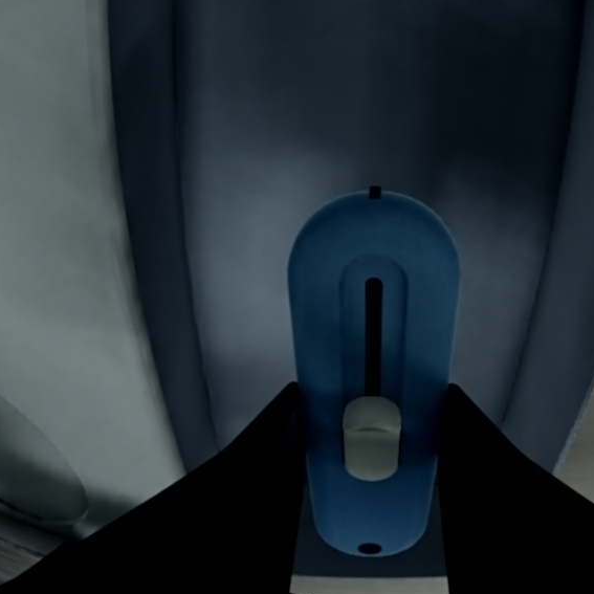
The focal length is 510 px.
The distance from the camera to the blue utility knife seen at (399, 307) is nine centimetres.
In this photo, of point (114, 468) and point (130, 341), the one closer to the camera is point (130, 341).
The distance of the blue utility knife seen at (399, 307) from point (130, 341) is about eight centimetres.
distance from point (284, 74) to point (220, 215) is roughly five centimetres
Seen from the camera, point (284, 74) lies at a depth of fifteen centimetres.
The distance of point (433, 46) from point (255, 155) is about seven centimetres.
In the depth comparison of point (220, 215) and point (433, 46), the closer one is point (433, 46).
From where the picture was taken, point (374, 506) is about twelve centimetres away.
